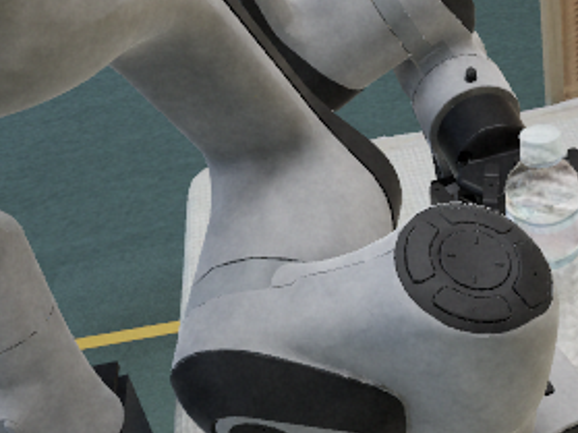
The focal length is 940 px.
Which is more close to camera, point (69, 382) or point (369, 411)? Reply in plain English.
Point (369, 411) is in front.
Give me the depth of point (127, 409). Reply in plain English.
I'd estimate 95.2 centimetres.
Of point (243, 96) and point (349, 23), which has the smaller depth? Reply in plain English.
That's point (243, 96).
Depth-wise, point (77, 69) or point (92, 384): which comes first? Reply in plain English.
Point (77, 69).
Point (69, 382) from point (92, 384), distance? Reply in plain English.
Just about 3.4 centimetres.
